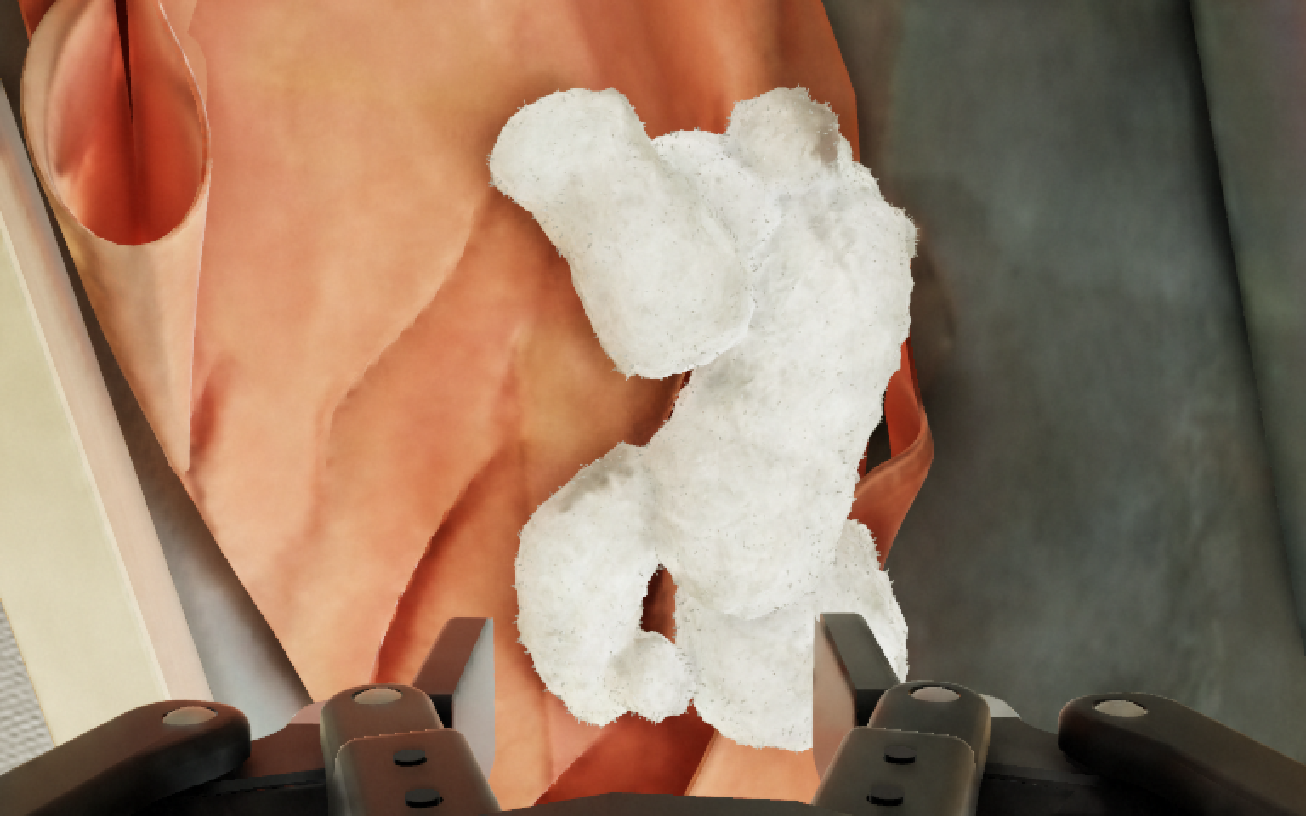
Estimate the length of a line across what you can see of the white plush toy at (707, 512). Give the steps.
True size ≈ 15.8 cm
Edge pixels: (702, 132), (711, 723)
Size in the image = √((711 - 702)² + (723 - 132)²) = 591 px
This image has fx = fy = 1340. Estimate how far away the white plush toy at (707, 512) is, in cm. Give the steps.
Distance from the camera = focal length × true size / size in the image = 1340 × 15.8 / 591 = 35.8 cm
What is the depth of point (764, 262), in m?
0.352
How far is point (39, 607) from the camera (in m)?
0.207
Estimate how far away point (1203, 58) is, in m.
0.501
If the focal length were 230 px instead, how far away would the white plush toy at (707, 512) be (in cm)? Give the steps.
Distance from the camera = focal length × true size / size in the image = 230 × 15.8 / 591 = 6.1 cm
